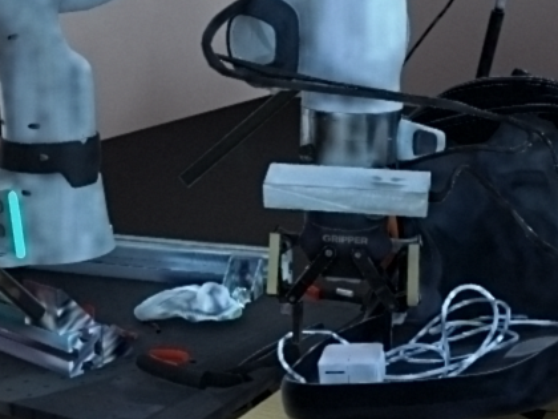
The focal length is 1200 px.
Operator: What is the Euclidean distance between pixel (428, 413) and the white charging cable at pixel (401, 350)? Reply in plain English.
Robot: About 8.1 inches apart.
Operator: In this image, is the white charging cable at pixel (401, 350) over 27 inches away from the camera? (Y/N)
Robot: Y
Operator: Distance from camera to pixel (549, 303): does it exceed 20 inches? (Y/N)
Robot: Y
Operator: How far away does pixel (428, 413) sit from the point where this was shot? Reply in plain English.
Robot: Roughly 38.3 inches from the viewpoint.
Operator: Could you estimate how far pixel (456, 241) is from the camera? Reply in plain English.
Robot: Roughly 47.6 inches.
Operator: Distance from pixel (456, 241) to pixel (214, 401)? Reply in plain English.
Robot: The distance is about 11.4 inches.
